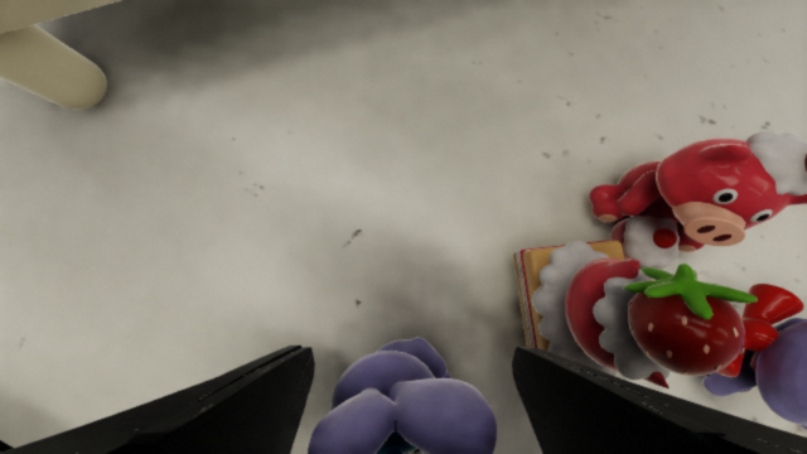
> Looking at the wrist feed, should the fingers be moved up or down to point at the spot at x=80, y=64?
up
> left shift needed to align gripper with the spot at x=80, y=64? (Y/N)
Y.
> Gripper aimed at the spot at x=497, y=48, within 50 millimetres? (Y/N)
N.
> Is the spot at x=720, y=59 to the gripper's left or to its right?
right
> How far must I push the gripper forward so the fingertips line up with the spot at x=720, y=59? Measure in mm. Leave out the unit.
106
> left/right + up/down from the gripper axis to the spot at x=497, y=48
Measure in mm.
right: 44, then up: 86
